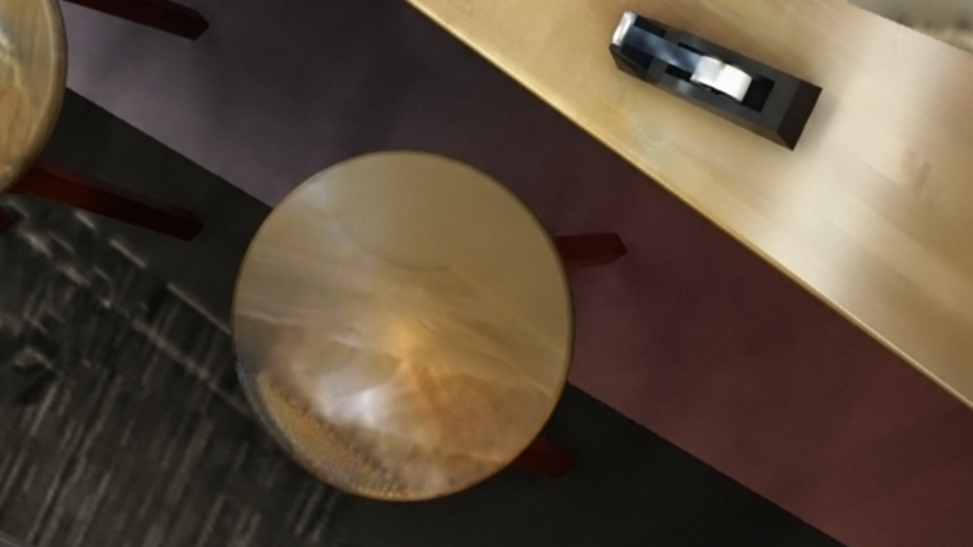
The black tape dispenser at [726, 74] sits 4.8ft from the camera.
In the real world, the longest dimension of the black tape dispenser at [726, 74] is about 0.5ft.
